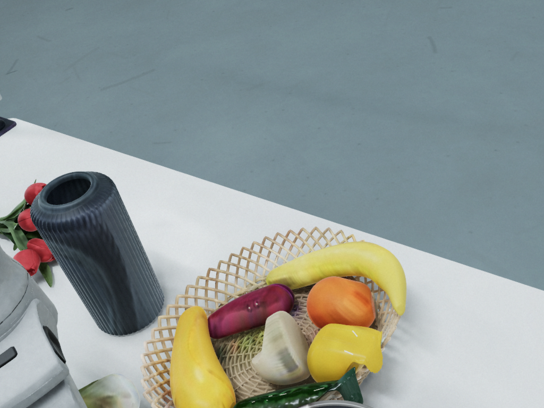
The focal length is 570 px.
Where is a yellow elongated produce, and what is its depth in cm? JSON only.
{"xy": [189, 373], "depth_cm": 60.4}
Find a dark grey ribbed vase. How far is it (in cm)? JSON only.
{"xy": [128, 290], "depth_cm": 69.0}
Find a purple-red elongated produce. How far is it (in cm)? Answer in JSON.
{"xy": [254, 304], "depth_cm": 68.1}
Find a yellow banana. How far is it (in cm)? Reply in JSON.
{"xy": [372, 258], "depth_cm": 64.3}
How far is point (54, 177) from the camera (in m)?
1.030
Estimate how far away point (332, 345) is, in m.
0.589
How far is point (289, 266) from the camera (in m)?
0.716
